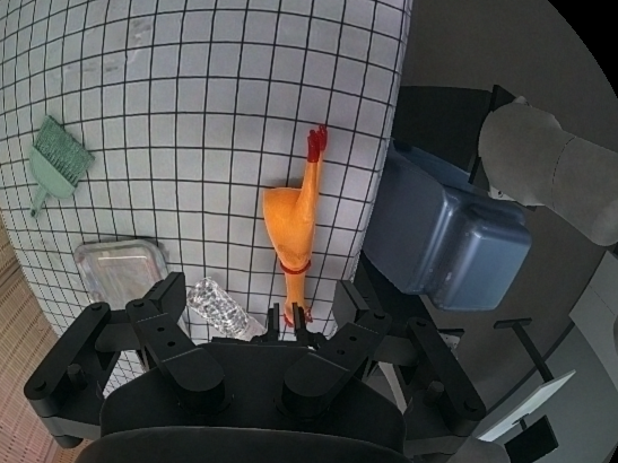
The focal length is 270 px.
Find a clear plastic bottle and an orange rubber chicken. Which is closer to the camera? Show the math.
Clear plastic bottle: at (217, 308), depth ~ 40.8 cm
Orange rubber chicken: at (295, 244), depth ~ 31.9 cm
Compare the depths: 31.9 < 40.8
Closer: orange rubber chicken
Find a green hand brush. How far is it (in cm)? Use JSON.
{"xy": [62, 184], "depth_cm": 31.9}
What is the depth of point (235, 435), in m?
0.028
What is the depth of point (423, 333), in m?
0.092
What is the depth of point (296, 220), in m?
0.294
